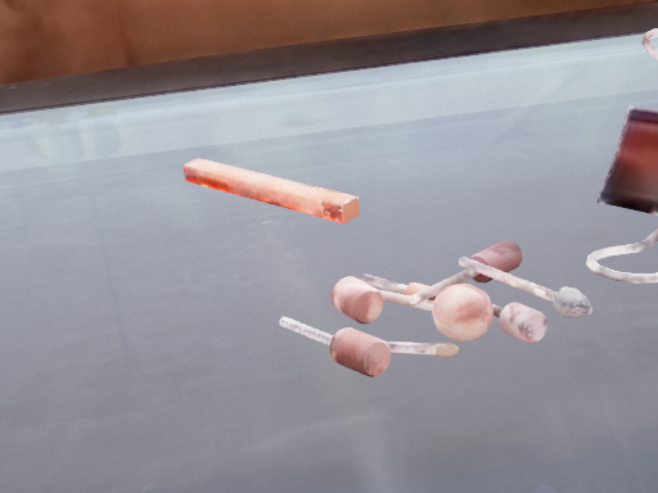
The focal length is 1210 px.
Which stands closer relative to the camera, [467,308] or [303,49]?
[467,308]

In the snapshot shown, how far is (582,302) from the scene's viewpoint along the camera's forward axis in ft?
1.02

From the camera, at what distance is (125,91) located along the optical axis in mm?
568

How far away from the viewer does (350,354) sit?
0.982 feet

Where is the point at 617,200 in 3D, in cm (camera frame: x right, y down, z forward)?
(8.8, -1.4, 36.8)

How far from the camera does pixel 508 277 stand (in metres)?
0.33

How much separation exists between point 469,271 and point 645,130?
0.08 meters

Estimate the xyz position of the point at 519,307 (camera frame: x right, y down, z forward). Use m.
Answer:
(0.048, 0.015, 0.307)

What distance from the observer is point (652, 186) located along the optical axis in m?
0.36

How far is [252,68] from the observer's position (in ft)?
1.89

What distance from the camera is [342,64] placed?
56.4 cm

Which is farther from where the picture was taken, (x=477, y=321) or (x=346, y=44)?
(x=346, y=44)

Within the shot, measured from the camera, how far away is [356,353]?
29.8cm

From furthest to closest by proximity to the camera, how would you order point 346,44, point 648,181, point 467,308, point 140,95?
1. point 346,44
2. point 140,95
3. point 648,181
4. point 467,308

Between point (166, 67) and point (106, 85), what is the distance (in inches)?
1.32

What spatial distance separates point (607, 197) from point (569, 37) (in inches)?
8.10

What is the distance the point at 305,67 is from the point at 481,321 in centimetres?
28.7
